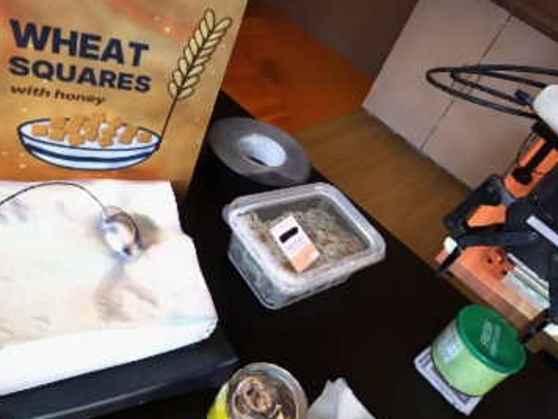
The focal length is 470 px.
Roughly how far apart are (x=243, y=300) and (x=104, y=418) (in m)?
0.18

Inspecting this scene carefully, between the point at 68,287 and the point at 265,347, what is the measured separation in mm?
210

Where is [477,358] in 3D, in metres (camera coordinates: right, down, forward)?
(0.215, 0.161, 0.484)

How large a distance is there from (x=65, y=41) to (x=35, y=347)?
23.6 cm

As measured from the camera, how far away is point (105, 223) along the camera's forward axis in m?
0.40

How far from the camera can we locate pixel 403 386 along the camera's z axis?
51.4 cm

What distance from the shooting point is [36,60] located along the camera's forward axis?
1.294ft

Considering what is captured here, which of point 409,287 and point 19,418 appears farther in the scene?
point 409,287

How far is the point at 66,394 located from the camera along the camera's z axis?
35.9 centimetres

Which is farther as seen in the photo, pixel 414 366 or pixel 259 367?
pixel 414 366

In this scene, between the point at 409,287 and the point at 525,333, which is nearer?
the point at 525,333

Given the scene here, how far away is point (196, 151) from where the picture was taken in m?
0.52

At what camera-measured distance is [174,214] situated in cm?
47.0

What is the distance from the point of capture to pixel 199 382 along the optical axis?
41.2 cm

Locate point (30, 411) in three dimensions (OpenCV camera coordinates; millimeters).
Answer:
(-174, 143, 340)

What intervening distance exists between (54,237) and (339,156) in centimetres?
205.1

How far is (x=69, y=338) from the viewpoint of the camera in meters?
0.33
